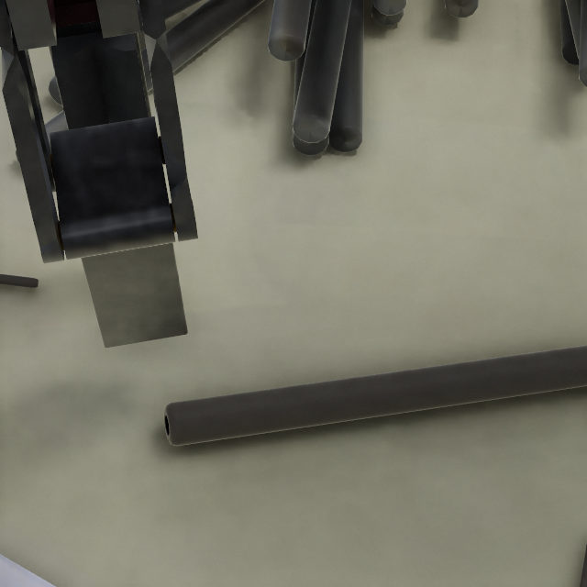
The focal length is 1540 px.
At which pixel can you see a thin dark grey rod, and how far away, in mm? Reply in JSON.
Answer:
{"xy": [29, 282], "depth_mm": 416}

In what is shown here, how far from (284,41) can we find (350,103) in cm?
3.0

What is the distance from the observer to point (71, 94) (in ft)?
1.178

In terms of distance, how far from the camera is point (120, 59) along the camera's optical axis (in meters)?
0.354

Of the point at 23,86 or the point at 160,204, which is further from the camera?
the point at 160,204

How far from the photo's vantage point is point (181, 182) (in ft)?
0.994

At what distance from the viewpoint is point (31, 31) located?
0.894 ft

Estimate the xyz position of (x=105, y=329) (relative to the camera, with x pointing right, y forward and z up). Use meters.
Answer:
(-0.045, 0.371, -0.009)

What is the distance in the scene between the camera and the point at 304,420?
0.390 metres

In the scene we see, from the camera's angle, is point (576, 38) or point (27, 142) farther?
point (576, 38)

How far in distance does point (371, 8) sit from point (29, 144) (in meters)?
0.240

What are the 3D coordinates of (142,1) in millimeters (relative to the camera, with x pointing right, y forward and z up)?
(-27, 274, 52)

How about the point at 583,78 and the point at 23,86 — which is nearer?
the point at 23,86

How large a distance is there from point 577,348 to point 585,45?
0.110 metres

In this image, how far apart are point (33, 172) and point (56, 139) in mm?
26

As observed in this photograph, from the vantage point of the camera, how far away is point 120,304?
363 millimetres

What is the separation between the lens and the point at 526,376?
15.93 inches

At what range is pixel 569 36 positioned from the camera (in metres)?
0.506
